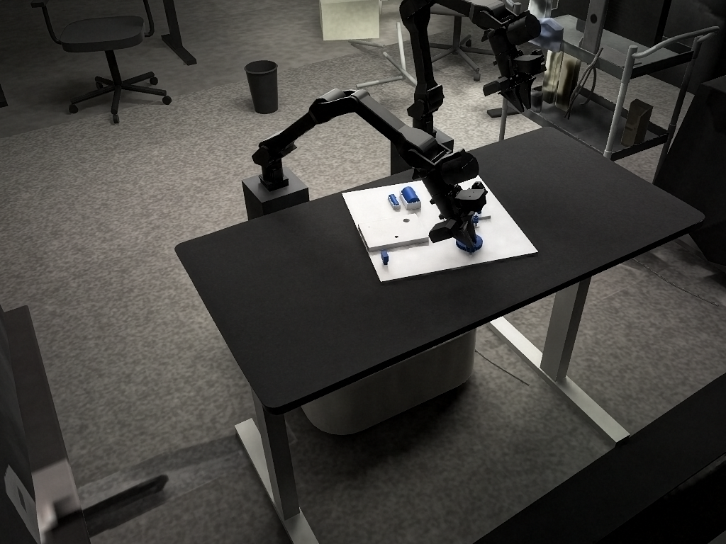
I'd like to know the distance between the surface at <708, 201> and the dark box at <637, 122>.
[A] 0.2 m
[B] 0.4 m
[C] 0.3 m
B

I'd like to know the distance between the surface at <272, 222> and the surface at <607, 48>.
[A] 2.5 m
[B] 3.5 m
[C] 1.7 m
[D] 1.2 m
C

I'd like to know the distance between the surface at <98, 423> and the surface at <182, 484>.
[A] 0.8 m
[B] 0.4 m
B

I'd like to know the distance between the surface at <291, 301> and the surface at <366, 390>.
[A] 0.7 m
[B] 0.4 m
A

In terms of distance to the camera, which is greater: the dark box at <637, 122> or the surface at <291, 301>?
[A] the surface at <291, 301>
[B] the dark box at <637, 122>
B

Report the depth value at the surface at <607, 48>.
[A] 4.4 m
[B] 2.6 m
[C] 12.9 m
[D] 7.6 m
B

